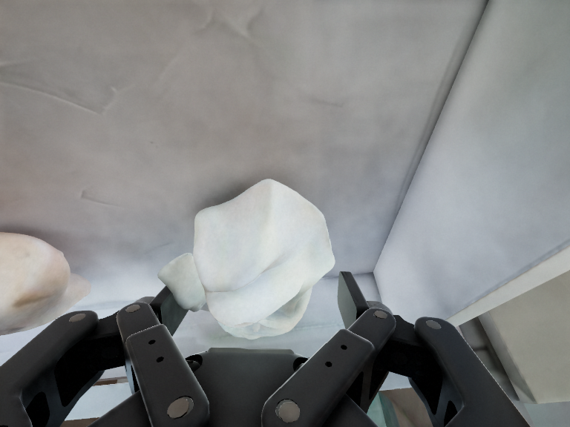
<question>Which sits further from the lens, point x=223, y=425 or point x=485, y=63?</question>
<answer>point x=485, y=63</answer>
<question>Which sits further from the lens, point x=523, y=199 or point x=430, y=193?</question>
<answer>point x=430, y=193</answer>
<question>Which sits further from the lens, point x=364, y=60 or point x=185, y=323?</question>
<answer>point x=185, y=323</answer>
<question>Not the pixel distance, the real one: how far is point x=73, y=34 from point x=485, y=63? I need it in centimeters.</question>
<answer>13.2</answer>
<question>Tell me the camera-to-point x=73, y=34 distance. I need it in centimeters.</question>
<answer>7.8</answer>
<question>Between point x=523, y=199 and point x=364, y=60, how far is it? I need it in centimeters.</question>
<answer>6.8</answer>
